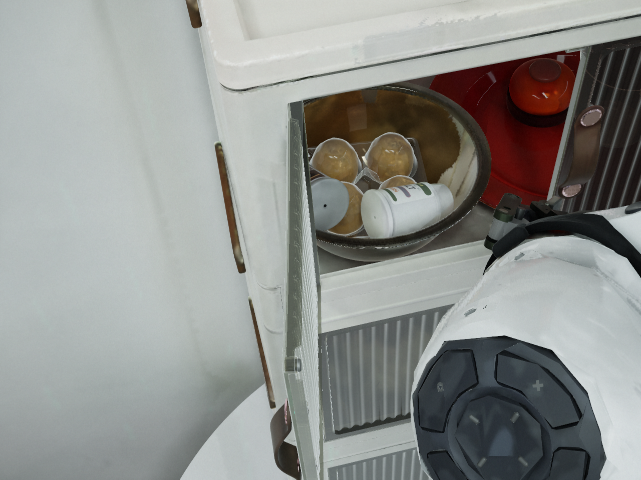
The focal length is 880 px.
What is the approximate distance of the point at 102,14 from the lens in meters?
0.830

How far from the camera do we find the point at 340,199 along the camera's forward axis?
0.701m

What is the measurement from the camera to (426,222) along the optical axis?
698mm

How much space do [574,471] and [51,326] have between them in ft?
3.201

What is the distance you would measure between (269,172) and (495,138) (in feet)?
1.094

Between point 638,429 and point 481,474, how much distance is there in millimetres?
54

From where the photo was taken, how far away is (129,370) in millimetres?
1283

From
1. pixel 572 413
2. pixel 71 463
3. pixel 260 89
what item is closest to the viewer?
pixel 572 413

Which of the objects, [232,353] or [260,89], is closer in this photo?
[260,89]

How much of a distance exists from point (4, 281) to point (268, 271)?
53.9 cm

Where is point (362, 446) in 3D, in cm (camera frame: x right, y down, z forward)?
(4.5, 21.8, 92.3)

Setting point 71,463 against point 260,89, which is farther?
point 71,463

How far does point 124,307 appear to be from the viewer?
3.833 feet

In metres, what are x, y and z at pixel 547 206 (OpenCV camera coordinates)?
(0.149, -0.022, 0.574)

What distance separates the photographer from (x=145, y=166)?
0.990m

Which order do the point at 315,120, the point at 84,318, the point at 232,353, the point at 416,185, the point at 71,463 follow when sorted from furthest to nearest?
the point at 71,463 > the point at 232,353 > the point at 84,318 > the point at 315,120 > the point at 416,185

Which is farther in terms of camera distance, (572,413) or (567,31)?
(567,31)

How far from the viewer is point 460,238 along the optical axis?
2.529 feet

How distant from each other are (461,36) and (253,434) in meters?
0.851

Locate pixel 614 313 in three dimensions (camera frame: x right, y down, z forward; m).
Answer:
(0.111, 0.028, 0.330)

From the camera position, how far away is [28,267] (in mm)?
1060

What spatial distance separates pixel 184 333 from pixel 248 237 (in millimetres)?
644

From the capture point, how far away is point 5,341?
115.4 centimetres
